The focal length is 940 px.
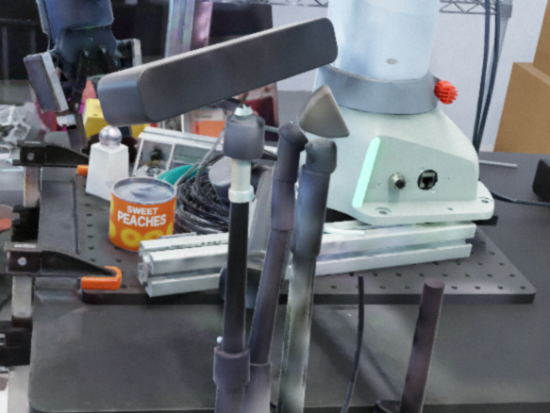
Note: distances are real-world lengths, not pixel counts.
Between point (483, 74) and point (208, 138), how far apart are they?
34.2 centimetres

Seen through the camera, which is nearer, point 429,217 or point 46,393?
point 46,393

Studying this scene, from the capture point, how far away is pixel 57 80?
0.946m

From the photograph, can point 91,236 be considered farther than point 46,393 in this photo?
Yes

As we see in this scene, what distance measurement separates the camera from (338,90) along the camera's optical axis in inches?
36.80

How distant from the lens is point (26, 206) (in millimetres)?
1100

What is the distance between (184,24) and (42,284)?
47.0 centimetres

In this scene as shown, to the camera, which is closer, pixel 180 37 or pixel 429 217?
pixel 429 217

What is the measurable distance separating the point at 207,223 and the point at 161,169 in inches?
7.57

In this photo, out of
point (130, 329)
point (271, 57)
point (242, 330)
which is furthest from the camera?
point (130, 329)

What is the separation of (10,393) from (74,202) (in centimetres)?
23.7

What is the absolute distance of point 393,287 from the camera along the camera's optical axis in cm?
92.5

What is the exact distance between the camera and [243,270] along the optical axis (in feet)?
1.976

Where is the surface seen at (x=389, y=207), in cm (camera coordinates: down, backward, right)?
(0.1, -96.4, 11.7)

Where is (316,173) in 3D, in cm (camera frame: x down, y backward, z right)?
(-2.2, -62.4, 2.8)

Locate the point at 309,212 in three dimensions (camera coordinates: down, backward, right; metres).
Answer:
(0.004, -0.635, 0.024)

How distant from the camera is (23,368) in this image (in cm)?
88.5

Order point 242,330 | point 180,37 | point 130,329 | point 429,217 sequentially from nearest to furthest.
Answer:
point 242,330
point 130,329
point 429,217
point 180,37

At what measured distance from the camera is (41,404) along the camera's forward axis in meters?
0.708

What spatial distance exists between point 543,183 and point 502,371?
445 millimetres

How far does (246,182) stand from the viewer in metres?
0.577

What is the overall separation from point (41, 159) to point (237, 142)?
56.8cm

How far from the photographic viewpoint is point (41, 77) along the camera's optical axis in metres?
0.945
